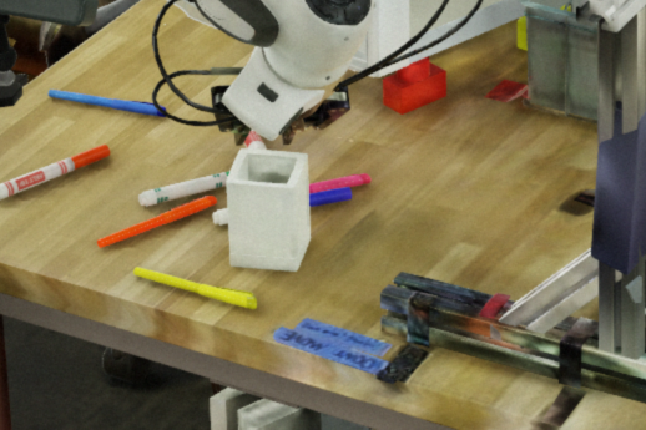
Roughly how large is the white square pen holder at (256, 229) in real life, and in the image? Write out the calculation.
Physical size ≈ 11.6 cm
Opposite edges: (266, 149), (270, 268)
Size in the image = √((270 − 266)² + (268 − 149)²) = 119 px
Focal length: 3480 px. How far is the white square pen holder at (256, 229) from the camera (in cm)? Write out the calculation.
Depth = focal length × physical size ÷ size in the image = 3480 × 11.6 ÷ 119 = 339.2 cm
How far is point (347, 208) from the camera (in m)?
3.460
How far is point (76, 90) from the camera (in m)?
3.689
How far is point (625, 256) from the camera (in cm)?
305.7
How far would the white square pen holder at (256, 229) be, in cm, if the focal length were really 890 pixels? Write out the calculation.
Depth = focal length × physical size ÷ size in the image = 890 × 11.6 ÷ 119 = 86.8 cm
